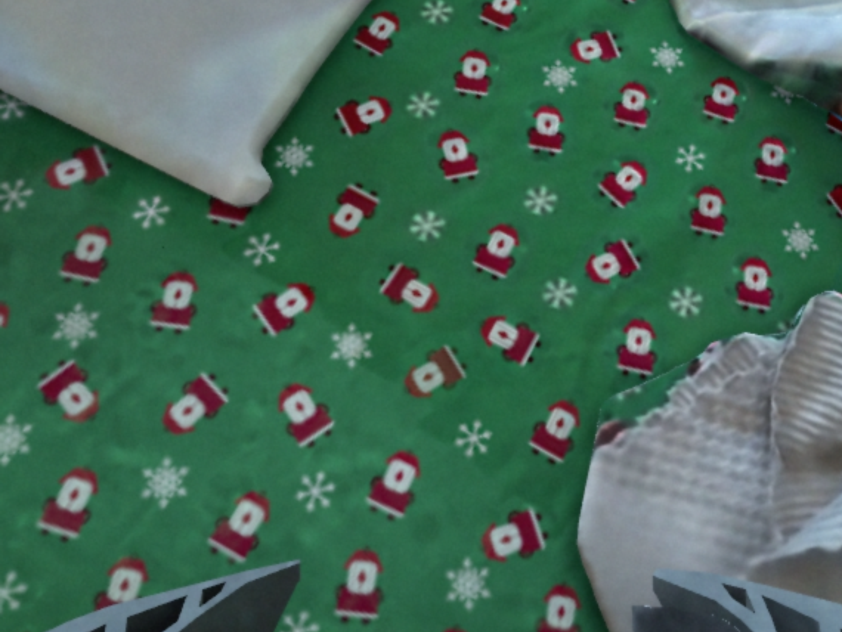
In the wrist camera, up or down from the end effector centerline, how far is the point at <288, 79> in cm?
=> Jog 15.5 cm up.
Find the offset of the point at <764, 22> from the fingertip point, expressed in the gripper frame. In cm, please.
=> 12.2 cm to the right, 18.6 cm up and 9.8 cm forward to get there.
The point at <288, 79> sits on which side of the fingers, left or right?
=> Left, I think.
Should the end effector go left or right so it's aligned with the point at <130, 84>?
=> Left!
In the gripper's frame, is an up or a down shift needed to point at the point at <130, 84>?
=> For pointing at the point at <130, 84>, the required vertical shift in the tool frame is up.
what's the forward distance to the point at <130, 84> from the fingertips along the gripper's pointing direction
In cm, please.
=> 7.5 cm from the fingertips.
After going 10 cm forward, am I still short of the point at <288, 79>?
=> no
